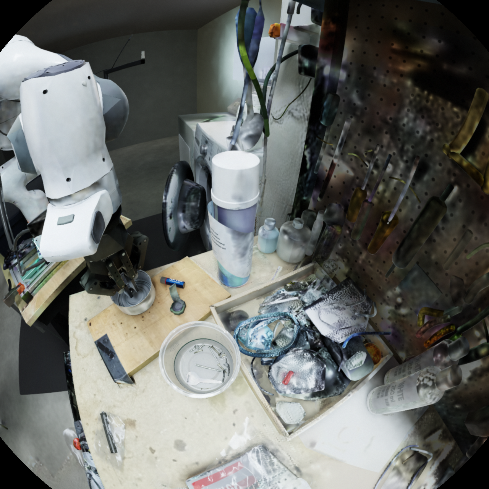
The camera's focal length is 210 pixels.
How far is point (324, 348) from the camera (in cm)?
31.4
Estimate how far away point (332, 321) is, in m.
0.325
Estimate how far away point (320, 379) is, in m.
0.260
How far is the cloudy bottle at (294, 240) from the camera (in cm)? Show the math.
Actual size ≈ 6.8 cm
Edge pixels: (278, 235), (308, 245)
Size in pixels = √((308 − 278)² + (245 − 235)²) = 32 px
Depth = focal length × actual size / size in pixels = 210 × 6.8 / 32 = 44.6 cm
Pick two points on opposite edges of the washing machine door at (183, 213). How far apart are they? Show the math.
Actual size ≈ 51.6 cm
Edge pixels: (181, 249), (187, 161)
Size in pixels = √((187 − 181)² + (249 − 161)²) = 88 px
